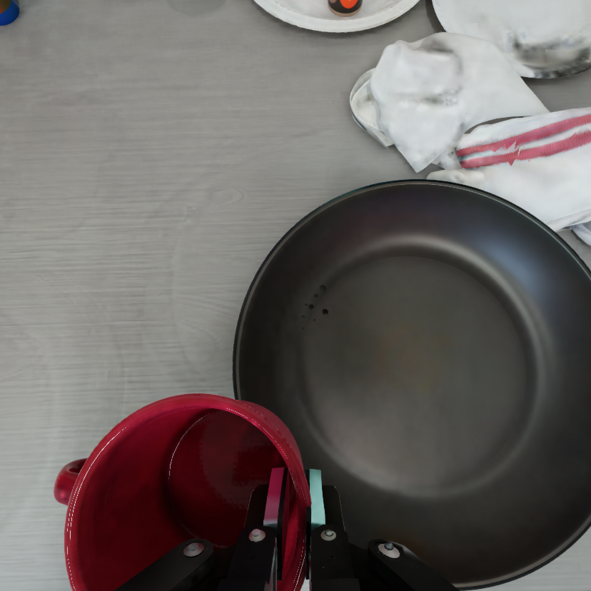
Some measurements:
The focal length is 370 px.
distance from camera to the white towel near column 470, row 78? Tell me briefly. It's roughly 35.0 centimetres from the lens.
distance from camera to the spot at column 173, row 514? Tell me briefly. It's roughly 20.7 centimetres from the lens.
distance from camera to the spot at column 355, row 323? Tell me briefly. It's roughly 34.7 centimetres from the lens.
